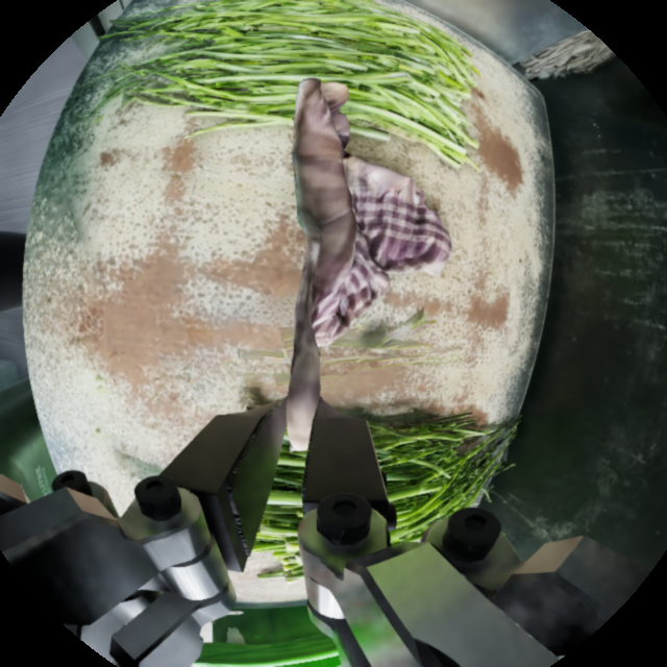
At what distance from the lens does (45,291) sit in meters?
0.148

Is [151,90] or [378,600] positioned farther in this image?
[151,90]

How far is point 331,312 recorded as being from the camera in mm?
198

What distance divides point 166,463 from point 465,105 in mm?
514

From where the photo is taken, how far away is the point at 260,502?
4.7cm

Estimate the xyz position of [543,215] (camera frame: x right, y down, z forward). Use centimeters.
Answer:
(30.0, -16.9, 28.4)

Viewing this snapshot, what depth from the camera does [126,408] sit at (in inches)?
7.64

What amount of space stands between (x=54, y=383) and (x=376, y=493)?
1.018 feet

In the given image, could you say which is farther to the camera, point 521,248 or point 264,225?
point 521,248

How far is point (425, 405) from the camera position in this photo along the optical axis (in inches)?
11.11

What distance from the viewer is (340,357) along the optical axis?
0.791 feet

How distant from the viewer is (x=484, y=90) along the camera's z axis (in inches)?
8.66

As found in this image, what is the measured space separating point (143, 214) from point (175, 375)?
0.450ft

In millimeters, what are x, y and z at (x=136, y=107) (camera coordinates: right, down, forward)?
(-176, -201, 137)

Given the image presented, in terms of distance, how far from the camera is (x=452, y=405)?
29.5 centimetres

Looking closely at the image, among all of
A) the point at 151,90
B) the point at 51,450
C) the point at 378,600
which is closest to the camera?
the point at 378,600

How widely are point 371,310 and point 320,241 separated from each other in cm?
14.0

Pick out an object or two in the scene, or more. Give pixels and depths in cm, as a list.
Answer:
- green stalk [401,434]: 25.8 cm
- purple plaid cloth [345,252]: 12.1 cm
